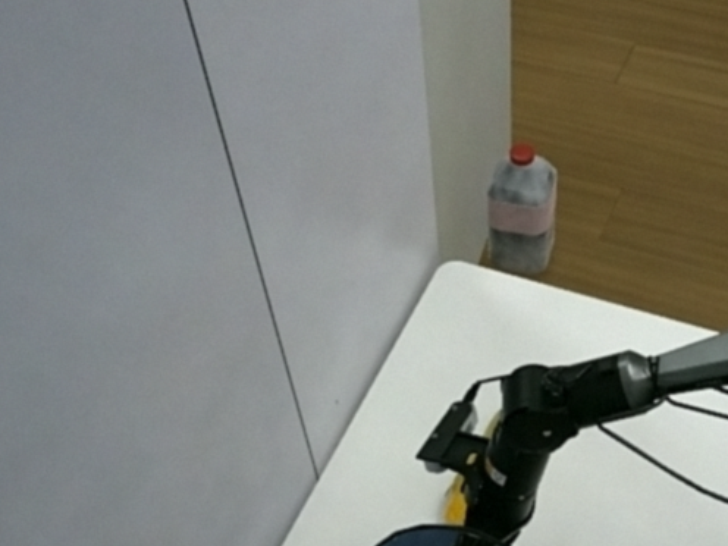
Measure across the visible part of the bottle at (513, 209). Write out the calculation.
Real size ≈ 15.1 cm
Edges: (487, 209), (554, 209)
Size in pixels = 554 − 487 = 67 px
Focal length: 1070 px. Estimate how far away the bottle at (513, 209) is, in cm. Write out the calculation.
Distance from the camera = focal length × real size ÷ size in pixels = 1070 × 15.1 ÷ 67 = 241.1 cm
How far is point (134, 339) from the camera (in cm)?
85.2
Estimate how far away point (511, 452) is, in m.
0.946
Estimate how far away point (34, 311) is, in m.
0.728
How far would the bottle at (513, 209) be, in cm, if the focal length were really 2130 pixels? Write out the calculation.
Distance from the camera = focal length × real size ÷ size in pixels = 2130 × 15.1 ÷ 67 = 480.0 cm
